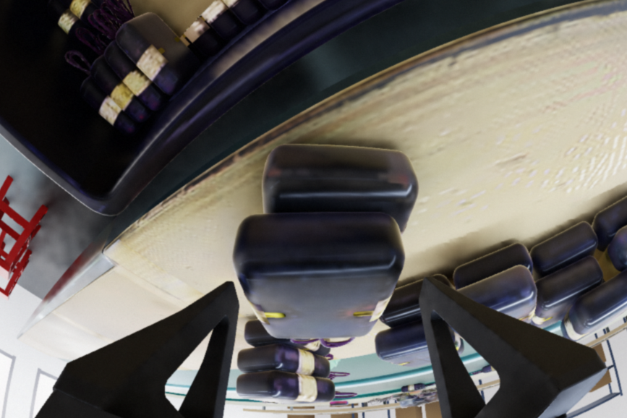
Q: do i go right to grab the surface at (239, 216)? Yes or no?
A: No
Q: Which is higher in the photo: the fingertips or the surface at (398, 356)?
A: The fingertips
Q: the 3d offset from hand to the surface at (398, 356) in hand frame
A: Right by 2.1 inches, down by 3.9 inches, forward by 1.4 inches
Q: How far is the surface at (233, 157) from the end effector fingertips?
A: About 2.7 inches
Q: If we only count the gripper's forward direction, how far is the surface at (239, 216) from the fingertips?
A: About 1.6 inches
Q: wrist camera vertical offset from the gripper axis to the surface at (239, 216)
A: Up by 0.6 inches
